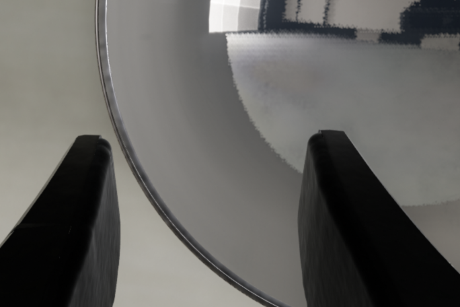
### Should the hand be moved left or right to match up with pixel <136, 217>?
Left.

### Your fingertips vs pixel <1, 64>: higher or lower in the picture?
Lower.

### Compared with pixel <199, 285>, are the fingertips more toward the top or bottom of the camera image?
Top.

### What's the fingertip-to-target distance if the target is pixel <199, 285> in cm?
12.7 centimetres.

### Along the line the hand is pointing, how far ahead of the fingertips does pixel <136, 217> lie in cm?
7.8 centimetres.

